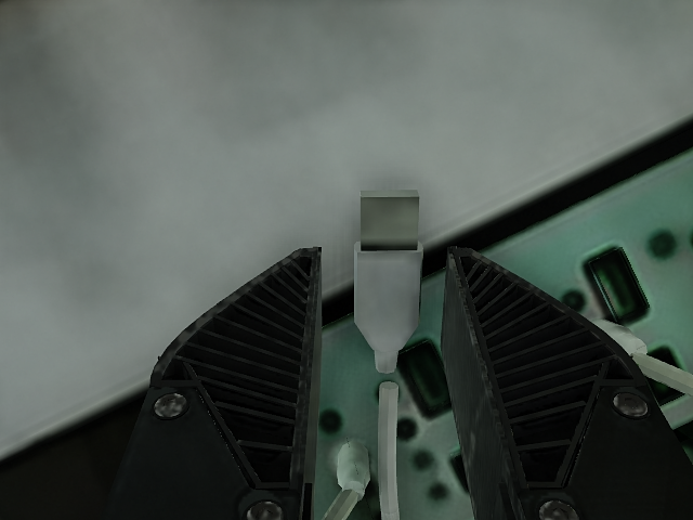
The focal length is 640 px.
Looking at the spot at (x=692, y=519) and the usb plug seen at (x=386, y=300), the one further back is the usb plug seen at (x=386, y=300).
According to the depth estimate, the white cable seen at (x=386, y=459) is 14.5 cm from the camera.
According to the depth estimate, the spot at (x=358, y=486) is 13.6 cm from the camera.
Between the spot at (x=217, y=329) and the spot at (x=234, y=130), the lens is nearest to the spot at (x=217, y=329).
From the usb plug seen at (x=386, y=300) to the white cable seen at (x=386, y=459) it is 3.7 cm.
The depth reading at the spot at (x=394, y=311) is 14.0 cm.
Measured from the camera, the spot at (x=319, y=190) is 14.9 cm away.
